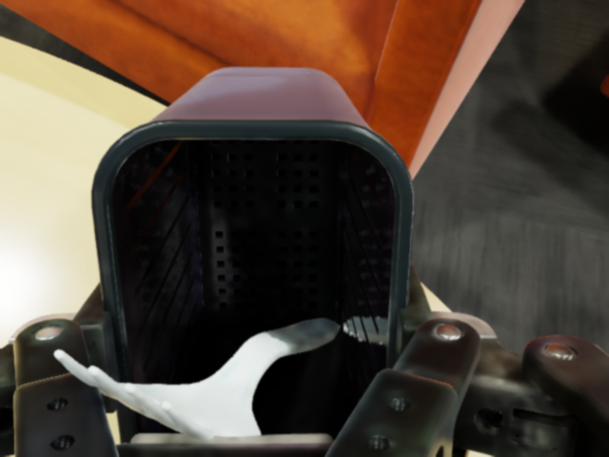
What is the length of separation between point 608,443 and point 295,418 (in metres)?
0.11

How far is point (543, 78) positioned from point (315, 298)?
113.2 centimetres

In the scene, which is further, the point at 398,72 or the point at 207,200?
the point at 398,72

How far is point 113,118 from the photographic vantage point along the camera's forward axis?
17.93 inches

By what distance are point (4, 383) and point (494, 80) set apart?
121.0cm

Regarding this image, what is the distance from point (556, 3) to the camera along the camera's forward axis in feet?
4.27

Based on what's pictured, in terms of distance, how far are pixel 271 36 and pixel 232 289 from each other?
0.48 m

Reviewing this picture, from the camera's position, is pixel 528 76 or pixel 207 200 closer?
pixel 207 200

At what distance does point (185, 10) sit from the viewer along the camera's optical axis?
2.252ft

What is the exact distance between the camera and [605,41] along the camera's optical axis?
1270mm

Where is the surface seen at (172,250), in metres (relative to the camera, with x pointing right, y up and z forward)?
(-0.038, -0.007, 0.182)

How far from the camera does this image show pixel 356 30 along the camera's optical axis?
662 millimetres

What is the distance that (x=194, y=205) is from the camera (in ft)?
0.70

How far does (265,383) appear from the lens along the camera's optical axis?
0.20m

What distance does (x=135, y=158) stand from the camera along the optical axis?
0.444 ft

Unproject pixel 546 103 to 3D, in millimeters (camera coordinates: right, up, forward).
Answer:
(462, 239, 1190)
